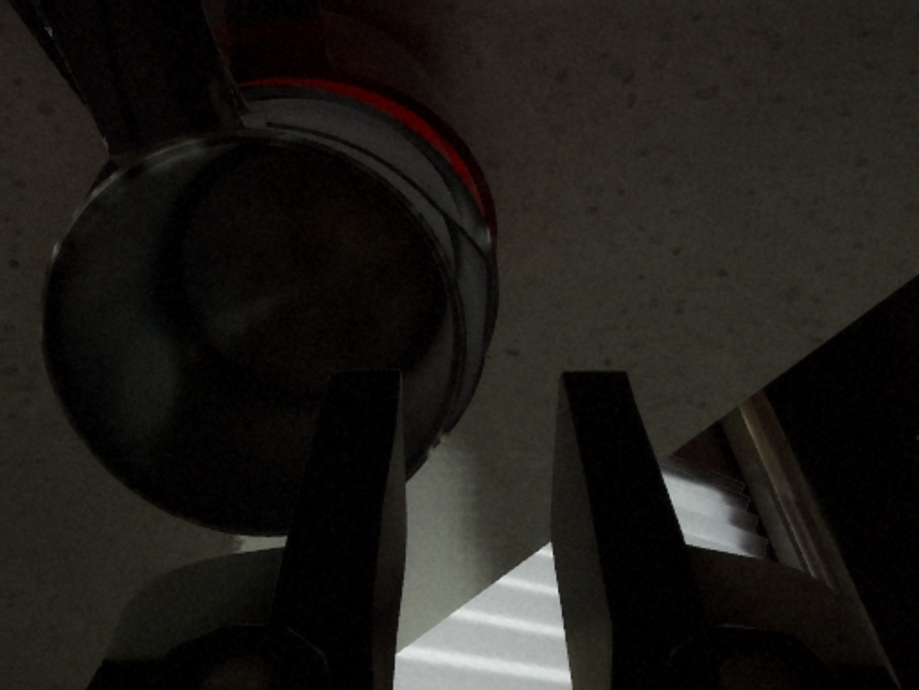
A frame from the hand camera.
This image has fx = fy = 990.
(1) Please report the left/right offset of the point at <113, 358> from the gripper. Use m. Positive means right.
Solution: -0.051
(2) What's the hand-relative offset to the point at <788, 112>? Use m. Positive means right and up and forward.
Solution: 0.064, 0.006, 0.109
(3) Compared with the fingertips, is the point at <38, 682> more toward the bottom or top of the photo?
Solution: bottom
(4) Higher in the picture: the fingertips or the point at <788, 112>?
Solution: the point at <788, 112>
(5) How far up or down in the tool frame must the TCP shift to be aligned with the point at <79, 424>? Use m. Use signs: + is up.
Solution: -0.012
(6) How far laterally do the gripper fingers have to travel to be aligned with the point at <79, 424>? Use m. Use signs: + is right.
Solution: -0.052
